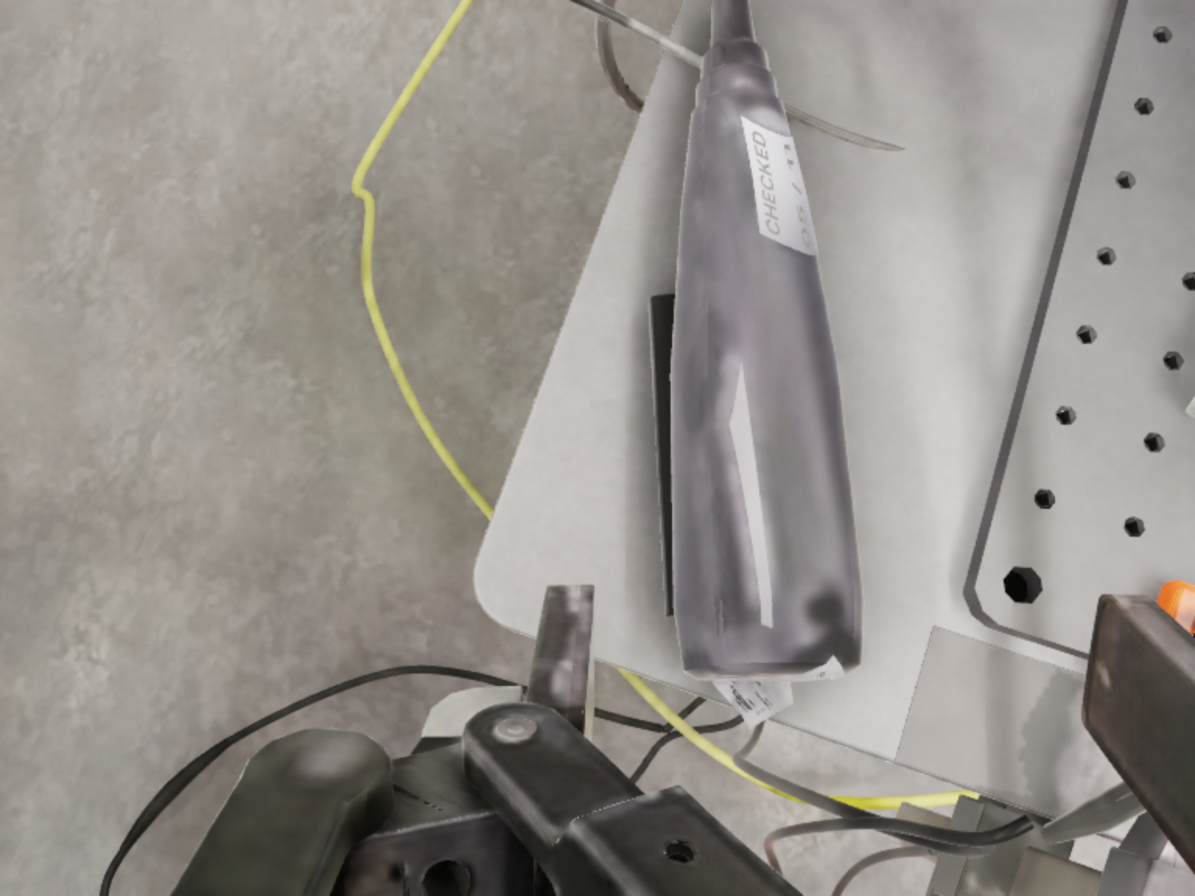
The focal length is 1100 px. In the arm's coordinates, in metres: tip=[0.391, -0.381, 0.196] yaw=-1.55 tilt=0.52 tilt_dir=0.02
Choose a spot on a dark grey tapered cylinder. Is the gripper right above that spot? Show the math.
Dark grey tapered cylinder: pixel (736, 450)
Going straight down, the gripper lands at: (752, 651)
Error right in the picture ≈ -0.002 m
Error up in the picture ≈ 0.050 m
Picture right, in the arm's axes = (cos(yaw), sin(yaw)) = (cos(-1.55), sin(-1.55)) = (0.021, -1.000)
Picture up, in the arm's axes = (-sin(yaw), cos(yaw)) = (1.000, 0.021)
Move = error right × picture right + error up × picture up = -0.002 × (0.021, -1.000) + 0.050 × (1.000, 0.021) = (0.050, 0.003) m
Goal = tip + move = (0.391, -0.381) + (0.050, 0.003) = (0.441, -0.378) m
Length of the move = √(0.050² + 0.003²) = 0.050 m
Lined up (within 0.02 m)? 0.050 ≥ 0.02, so no
